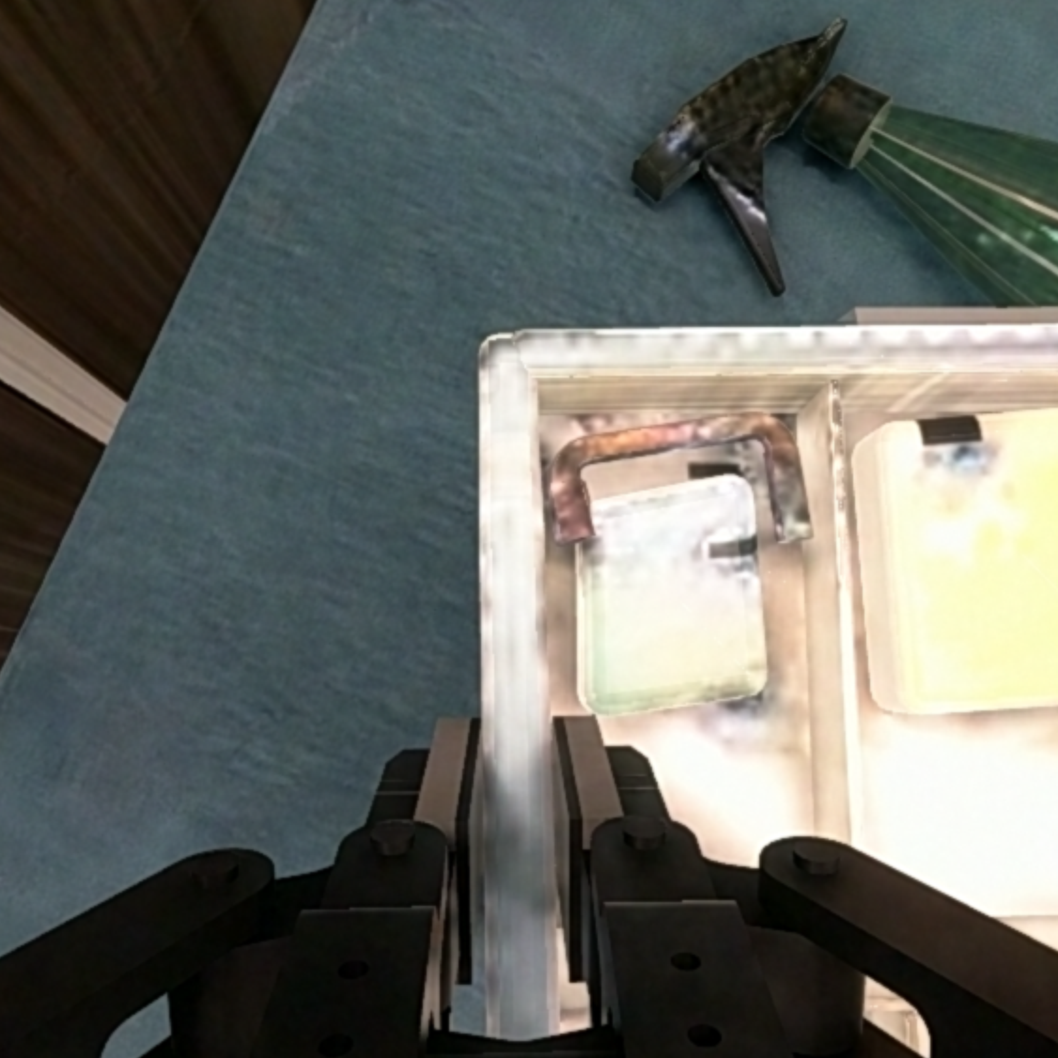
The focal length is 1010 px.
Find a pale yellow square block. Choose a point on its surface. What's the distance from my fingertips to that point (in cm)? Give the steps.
Where the fingertips would meet: at (518, 795), depth: about 15.1 cm
Pale yellow square block: at (1047, 542), depth: about 17.6 cm
Forward = object depth - fingertip depth = 17.6 - 15.1 = 2.5 cm
Right of the fingertips: about 9.2 cm
Down from the fingertips: about -3.8 cm
Straight-line distance = sqrt(forward^2 + right^2 + down^2) = sqrt(2.5^2 + 9.2^2 + (-3.8)^2) = 10.3 cm
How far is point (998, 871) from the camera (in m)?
0.188
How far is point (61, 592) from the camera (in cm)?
38.9
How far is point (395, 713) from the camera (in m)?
0.386
